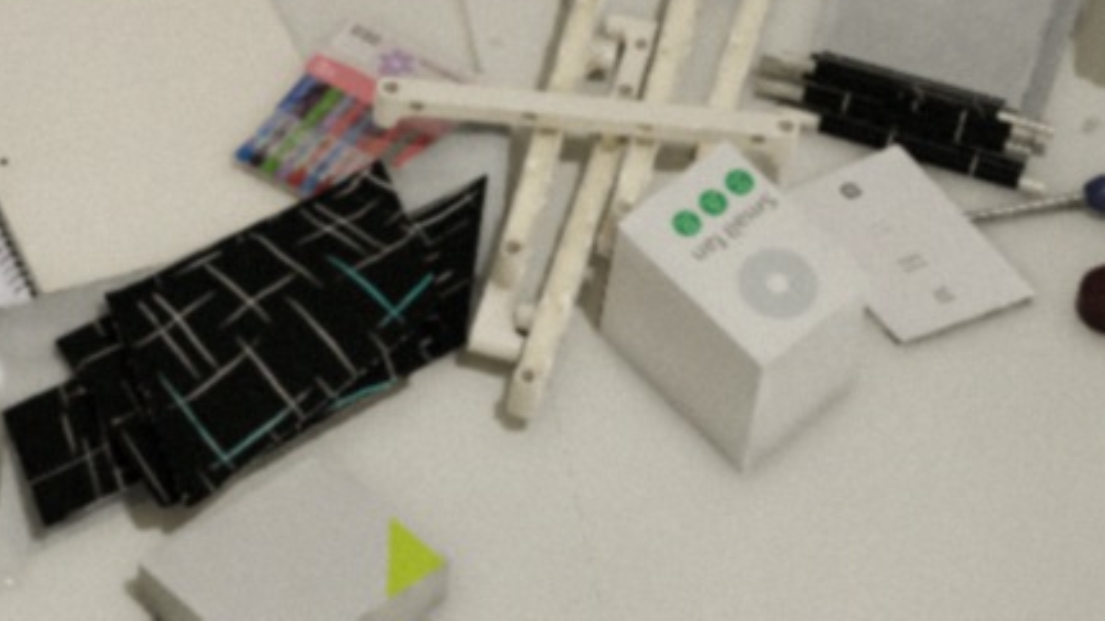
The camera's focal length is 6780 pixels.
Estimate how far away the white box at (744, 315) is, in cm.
428.7
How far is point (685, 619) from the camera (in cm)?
405.5
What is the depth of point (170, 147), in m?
4.275
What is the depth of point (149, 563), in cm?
402.0
